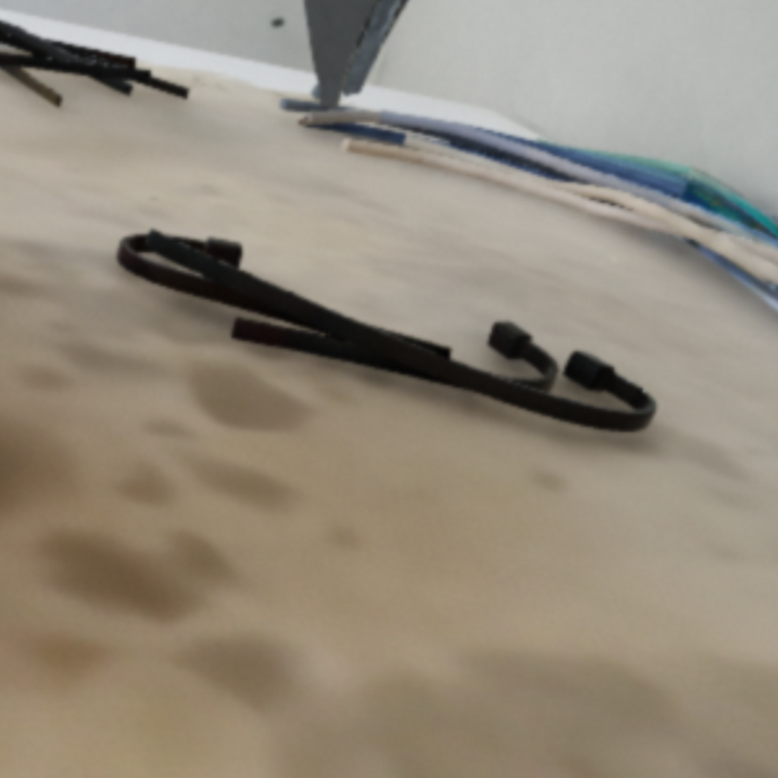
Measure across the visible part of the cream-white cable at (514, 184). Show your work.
Real size ≈ 14.8 cm
Opposite edges: (343, 140), (660, 222)
Size in the image = sqrt((660 - 343)^2 + (222 - 140)^2) = 327 px
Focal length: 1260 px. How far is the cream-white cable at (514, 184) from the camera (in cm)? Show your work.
Distance from the camera = focal length * real size / size in the image = 1260 * 14.8 / 327 = 57.0 cm
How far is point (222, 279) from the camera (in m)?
0.317
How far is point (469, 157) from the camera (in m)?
0.628
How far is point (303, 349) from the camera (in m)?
0.308
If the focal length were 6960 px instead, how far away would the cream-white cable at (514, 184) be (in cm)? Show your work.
Distance from the camera = focal length * real size / size in the image = 6960 * 14.8 / 327 = 315.0 cm
